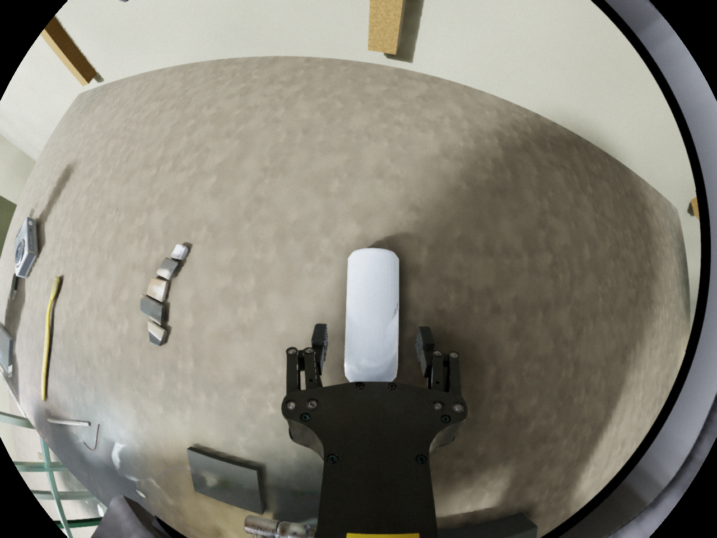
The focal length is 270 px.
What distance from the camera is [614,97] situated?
0.749 ft

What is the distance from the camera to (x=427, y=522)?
65mm

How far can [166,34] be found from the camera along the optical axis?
0.948 ft

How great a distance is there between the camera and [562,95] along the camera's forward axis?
0.28 metres

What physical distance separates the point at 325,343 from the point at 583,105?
1.672ft

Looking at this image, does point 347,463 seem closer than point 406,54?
Yes

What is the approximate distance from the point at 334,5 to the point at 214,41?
9.55 inches

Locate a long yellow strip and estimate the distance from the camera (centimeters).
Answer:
(56, 280), 20.8 centimeters

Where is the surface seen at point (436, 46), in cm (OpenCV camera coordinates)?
(11.4, -32.6, 29.5)

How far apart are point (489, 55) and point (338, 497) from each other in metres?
0.49

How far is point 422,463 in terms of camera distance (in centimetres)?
9.0

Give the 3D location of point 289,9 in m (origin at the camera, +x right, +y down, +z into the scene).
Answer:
(-0.103, -0.388, 0.268)

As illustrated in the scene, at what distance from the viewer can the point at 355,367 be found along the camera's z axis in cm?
17.6

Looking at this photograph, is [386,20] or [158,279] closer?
[158,279]

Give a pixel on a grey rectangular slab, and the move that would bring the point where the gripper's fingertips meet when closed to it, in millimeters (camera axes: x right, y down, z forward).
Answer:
(214, 477), offset (-139, 141, -9)

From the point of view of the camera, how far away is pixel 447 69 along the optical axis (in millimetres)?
331

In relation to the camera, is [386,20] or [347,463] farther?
[386,20]

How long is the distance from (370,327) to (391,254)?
0.05m

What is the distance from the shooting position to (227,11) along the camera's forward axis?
263mm
